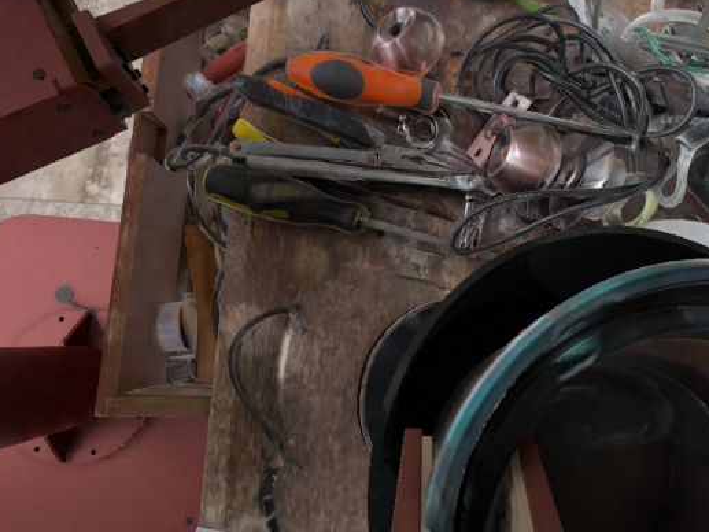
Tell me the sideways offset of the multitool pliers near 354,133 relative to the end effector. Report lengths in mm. left: 61 mm
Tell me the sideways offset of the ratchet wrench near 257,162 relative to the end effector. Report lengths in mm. left: 123 mm
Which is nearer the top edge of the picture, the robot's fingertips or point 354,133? point 354,133
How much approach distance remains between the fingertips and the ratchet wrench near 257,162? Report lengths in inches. 10.4 in
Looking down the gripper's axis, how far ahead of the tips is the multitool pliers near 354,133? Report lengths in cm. 29.3 cm
